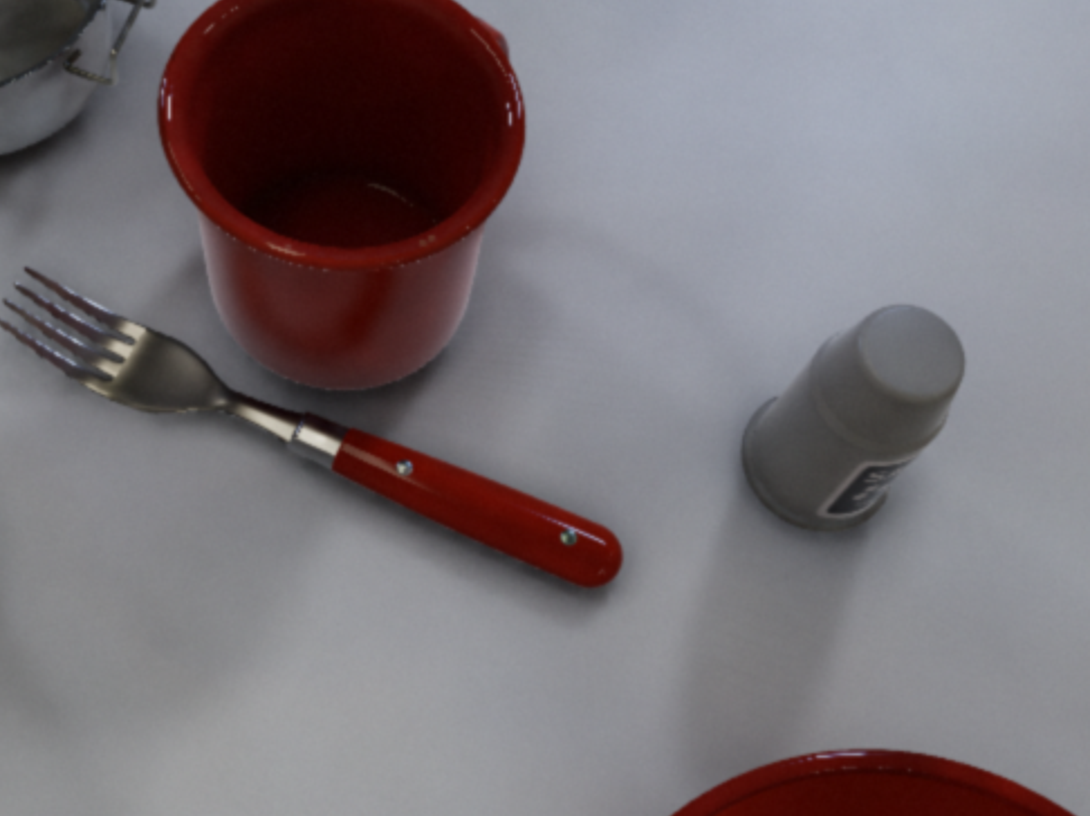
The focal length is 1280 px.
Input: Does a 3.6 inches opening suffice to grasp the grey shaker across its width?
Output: yes
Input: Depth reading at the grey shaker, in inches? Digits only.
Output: 13.1
